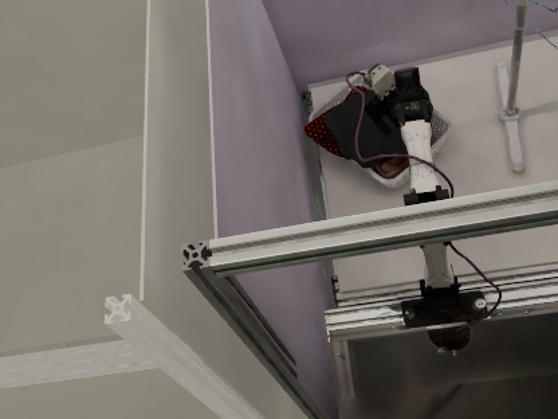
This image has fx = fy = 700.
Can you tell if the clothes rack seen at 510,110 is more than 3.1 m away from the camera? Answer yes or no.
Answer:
no
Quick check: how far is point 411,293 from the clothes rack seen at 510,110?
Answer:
roughly 0.59 m
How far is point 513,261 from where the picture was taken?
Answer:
Somewhere near 1.89 m.
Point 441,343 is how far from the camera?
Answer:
Approximately 1.83 m.
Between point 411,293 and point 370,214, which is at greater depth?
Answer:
Point 411,293, by depth.
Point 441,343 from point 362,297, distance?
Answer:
About 0.23 m apart.
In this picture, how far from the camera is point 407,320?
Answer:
Around 1.88 m.
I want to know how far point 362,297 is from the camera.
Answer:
Point 362,297 sits about 1.95 m away.
